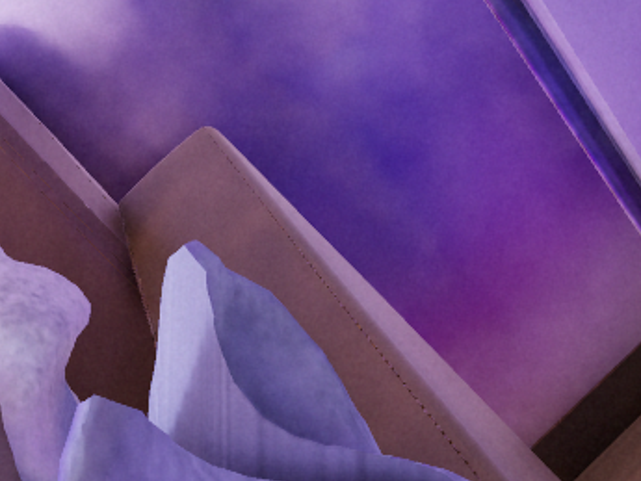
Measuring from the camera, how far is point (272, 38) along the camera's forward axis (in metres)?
0.75

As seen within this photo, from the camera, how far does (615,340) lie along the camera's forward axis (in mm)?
1011

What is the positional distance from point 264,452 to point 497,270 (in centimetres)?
77.8

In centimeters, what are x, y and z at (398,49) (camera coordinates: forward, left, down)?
(78.9, -7.4, -18.2)

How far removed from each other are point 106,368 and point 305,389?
0.40 meters

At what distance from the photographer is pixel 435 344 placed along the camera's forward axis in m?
0.93

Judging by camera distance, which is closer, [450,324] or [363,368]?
[363,368]

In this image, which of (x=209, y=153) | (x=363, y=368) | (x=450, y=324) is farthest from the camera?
(x=450, y=324)

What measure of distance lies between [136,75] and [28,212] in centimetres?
20.1

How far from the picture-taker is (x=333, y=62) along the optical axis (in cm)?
77.3

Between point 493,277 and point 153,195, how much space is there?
0.43 m

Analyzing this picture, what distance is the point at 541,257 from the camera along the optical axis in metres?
0.93

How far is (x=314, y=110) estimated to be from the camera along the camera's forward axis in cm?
78.4

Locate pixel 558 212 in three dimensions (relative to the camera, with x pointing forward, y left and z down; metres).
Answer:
(0.916, -0.262, -0.031)

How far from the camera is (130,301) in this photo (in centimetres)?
57.8

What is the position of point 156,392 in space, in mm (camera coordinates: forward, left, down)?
(173, 33, 31)

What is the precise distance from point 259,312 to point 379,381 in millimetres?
129

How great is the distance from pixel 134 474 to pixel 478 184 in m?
0.78

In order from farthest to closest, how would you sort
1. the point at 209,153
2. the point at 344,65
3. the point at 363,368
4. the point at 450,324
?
the point at 450,324 > the point at 344,65 > the point at 209,153 > the point at 363,368

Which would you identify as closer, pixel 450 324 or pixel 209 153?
pixel 209 153

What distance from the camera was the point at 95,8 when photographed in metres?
0.69

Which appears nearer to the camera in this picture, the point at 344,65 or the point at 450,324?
the point at 344,65

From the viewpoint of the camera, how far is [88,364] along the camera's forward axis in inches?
22.65
